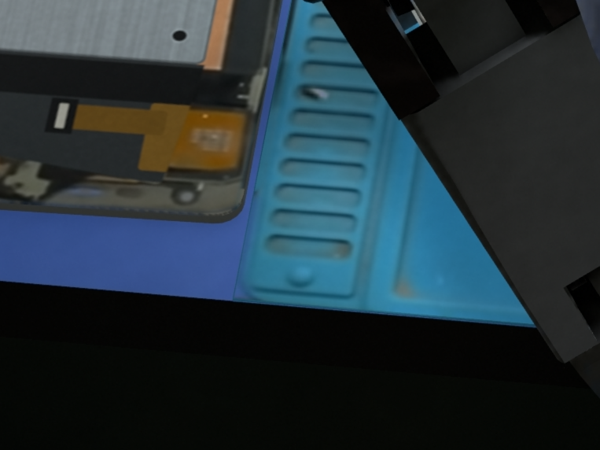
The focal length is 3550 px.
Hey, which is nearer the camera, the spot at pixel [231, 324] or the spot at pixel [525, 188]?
the spot at pixel [525, 188]
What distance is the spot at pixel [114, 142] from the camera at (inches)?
30.2in
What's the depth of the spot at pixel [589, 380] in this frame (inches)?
25.6in
